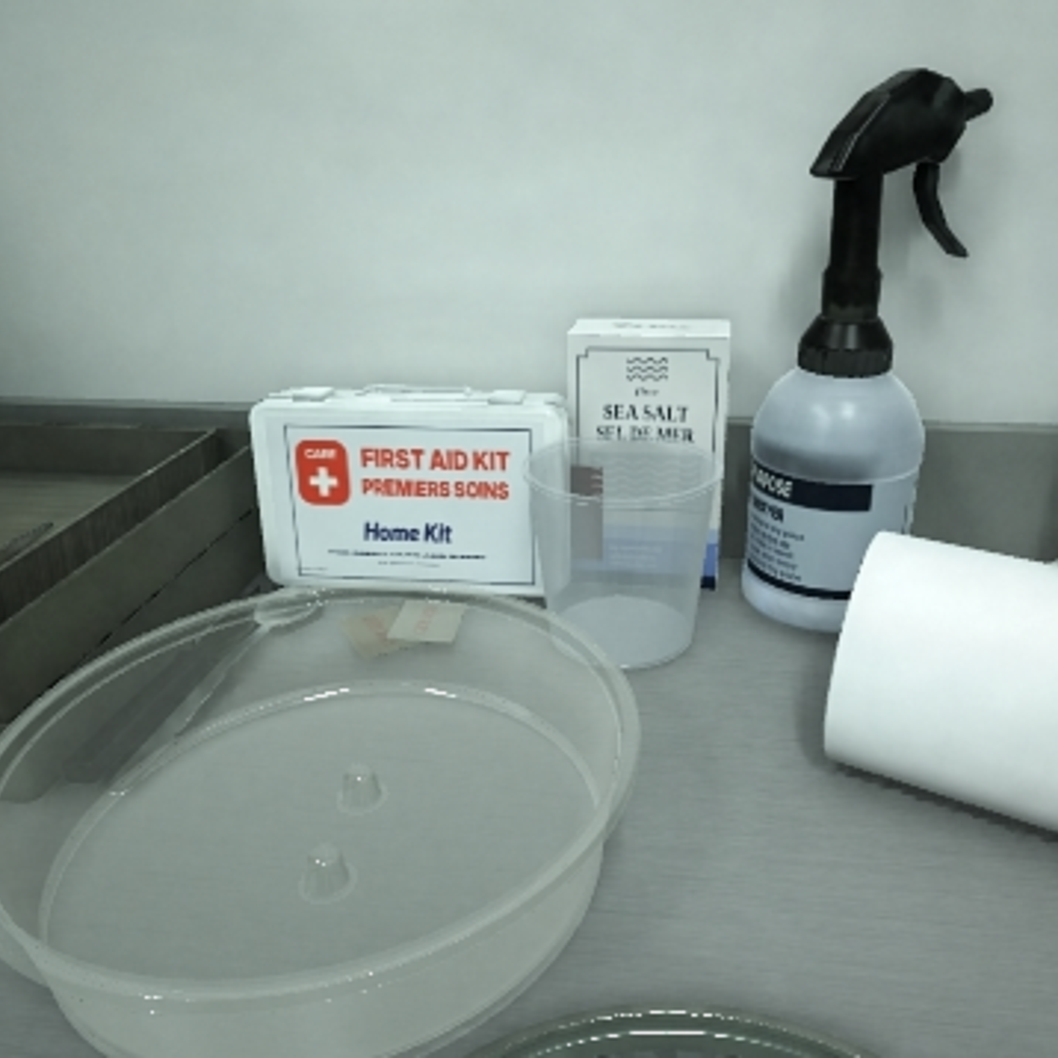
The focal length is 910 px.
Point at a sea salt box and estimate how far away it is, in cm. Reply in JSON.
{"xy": [666, 385], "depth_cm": 55.5}
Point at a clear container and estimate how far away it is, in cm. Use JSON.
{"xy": [435, 775], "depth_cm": 43.0}
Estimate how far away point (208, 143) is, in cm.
60.5
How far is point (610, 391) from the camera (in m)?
0.56
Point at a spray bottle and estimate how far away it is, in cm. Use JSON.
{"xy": [864, 421], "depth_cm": 50.4}
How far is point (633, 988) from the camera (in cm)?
32.7
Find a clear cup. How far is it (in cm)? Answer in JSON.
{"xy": [636, 518], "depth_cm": 47.2}
